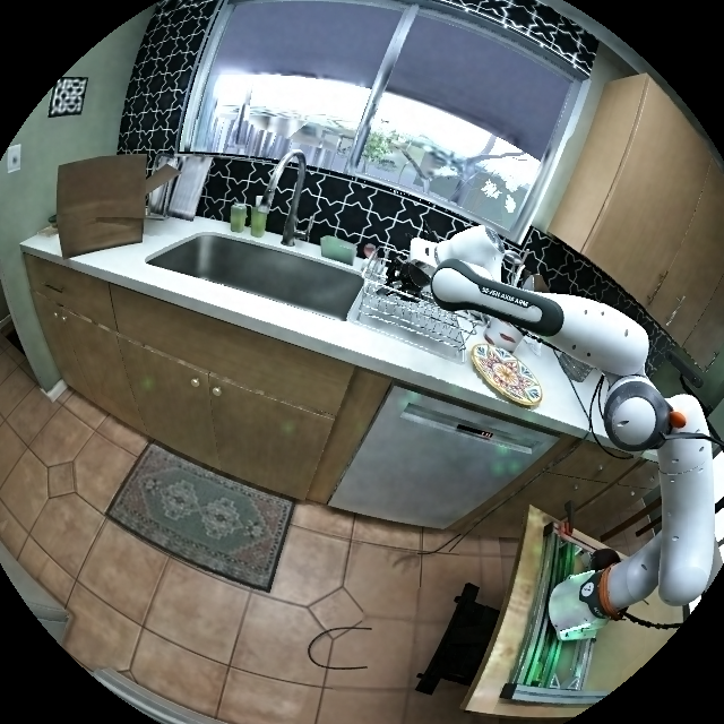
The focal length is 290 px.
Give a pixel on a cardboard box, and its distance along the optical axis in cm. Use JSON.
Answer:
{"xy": [101, 205], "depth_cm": 55.5}

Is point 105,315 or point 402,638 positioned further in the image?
point 402,638

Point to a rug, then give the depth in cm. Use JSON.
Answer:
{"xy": [248, 548], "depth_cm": 97.7}

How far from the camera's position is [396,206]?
99.8 cm

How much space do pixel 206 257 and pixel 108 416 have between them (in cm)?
109.4

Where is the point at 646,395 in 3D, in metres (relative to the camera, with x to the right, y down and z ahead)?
(0.385, 0.045, 0.247)

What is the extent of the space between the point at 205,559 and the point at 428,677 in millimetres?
1040

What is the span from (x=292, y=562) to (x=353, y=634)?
42.0 cm

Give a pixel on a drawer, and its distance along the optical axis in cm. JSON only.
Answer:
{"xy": [91, 299], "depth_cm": 67.7}

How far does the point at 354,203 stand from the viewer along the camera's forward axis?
1.010 metres

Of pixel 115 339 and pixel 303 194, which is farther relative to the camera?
pixel 303 194

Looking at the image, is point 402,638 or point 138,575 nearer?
point 138,575

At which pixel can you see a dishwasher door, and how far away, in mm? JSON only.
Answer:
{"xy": [421, 444], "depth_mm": 825}

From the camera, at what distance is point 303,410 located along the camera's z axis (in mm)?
801

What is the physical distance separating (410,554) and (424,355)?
3.487 ft

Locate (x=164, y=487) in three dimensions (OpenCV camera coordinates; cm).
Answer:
(-92.6, 58.6, 102.6)

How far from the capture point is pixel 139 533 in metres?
0.812

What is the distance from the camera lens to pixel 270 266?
3.431 feet

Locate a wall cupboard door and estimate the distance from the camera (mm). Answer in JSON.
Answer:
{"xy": [626, 236], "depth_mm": 610}

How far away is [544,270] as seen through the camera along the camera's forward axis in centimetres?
103.6

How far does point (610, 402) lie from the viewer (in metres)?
0.300

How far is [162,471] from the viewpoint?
107.7 cm
